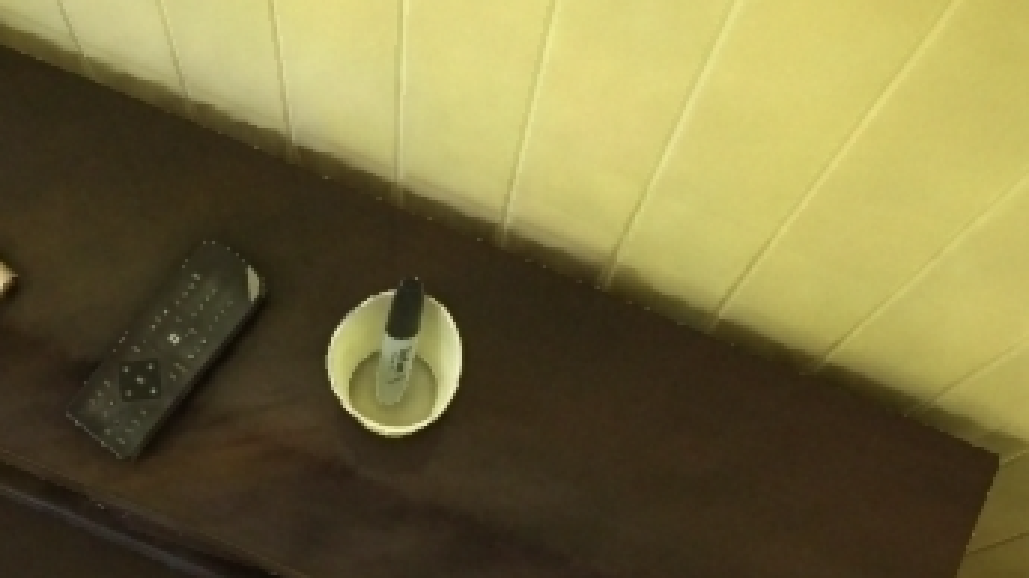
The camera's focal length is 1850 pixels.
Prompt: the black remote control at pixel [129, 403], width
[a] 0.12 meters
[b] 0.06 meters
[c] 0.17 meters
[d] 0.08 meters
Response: b

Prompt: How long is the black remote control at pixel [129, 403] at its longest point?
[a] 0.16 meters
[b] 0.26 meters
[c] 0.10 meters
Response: a

